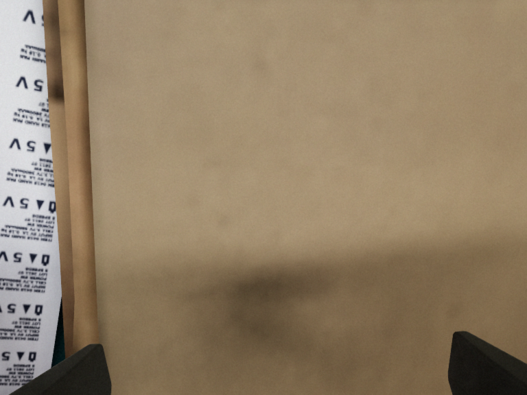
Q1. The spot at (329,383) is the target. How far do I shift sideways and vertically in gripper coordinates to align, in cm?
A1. Aligning the claw with the spot at (329,383) in the gripper frame takes 2.1 cm to the right and 5.4 cm down.

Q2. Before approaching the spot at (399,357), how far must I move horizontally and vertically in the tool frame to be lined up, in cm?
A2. Move 4.9 cm to the right and 5.0 cm down.

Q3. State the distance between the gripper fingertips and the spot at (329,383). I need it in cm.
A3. That's about 7.4 cm.

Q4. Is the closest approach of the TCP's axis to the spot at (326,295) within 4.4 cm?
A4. Yes

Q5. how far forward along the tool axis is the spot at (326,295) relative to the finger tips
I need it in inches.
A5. Something like 1.9 in.

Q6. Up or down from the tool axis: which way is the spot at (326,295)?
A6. For pointing at the spot at (326,295), the required vertical shift in the gripper's frame is down.

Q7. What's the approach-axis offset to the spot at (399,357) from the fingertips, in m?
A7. 0.056 m along the approach axis.

